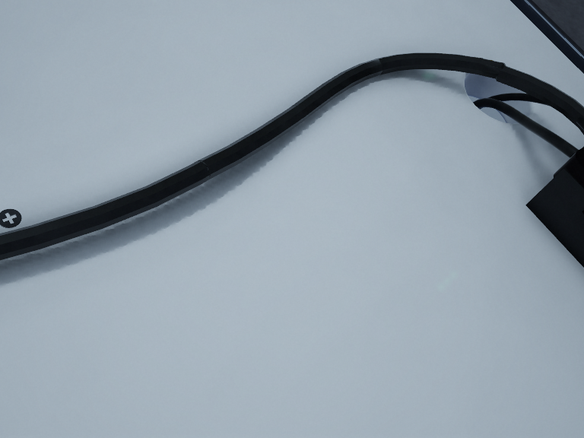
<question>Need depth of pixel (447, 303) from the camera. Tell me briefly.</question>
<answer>Estimated at 16.2cm.</answer>
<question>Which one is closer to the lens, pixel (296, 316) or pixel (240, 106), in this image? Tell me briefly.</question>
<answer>Closer: pixel (296, 316)</answer>
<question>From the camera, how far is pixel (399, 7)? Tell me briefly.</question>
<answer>22.4cm from the camera.</answer>
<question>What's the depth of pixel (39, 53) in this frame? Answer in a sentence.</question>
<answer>It's roughly 16.9cm from the lens.</answer>
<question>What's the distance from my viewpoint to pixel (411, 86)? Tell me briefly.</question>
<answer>Approximately 20.3cm.</answer>
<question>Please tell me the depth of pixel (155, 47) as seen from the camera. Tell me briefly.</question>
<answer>Close to 18.2cm.</answer>
